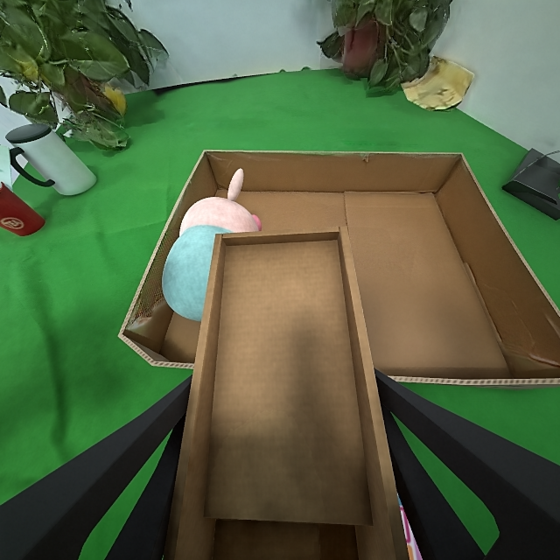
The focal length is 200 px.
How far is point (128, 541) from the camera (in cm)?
6.1
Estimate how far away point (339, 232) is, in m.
0.112
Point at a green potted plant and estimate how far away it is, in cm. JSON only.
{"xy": [46, 64], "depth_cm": 46.0}
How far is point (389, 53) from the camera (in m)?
0.620
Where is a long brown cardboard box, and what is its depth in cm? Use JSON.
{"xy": [290, 402], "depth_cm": 9.3}
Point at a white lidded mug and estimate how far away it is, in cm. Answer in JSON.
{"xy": [77, 176], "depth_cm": 43.1}
